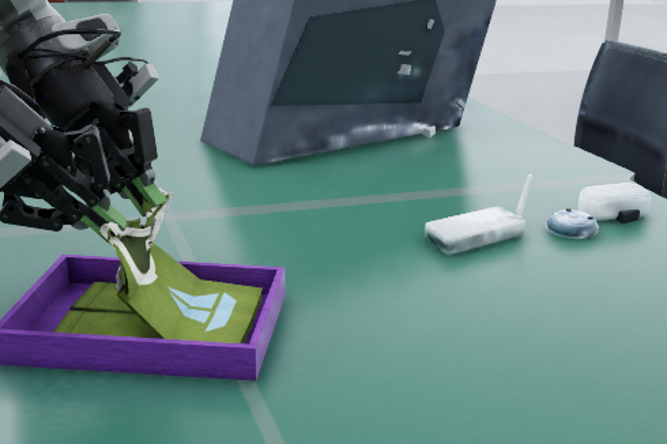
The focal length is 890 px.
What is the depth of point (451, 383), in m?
0.94
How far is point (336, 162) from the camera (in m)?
1.61
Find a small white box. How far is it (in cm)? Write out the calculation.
Location: (613, 198)
Opposite edges: (578, 203), (650, 203)
Size in pixels = 650 - 578 = 72 px
Physical size ≈ 11.7 cm
Distance = focal length · physical size / size in pixels = 890 · 11.7 / 72 = 144.6 cm
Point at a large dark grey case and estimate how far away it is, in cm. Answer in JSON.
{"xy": [324, 33], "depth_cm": 155.6}
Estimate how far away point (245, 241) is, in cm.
126.3
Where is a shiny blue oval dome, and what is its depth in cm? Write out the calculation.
Location: (580, 222)
Opposite edges: (546, 223), (595, 223)
Size in pixels = 595 - 546 = 49 px
Physical size ≈ 7.4 cm
Distance = focal length · physical size / size in pixels = 890 · 7.4 / 49 = 134.4 cm
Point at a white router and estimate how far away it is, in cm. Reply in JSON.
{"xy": [445, 233], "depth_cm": 126.0}
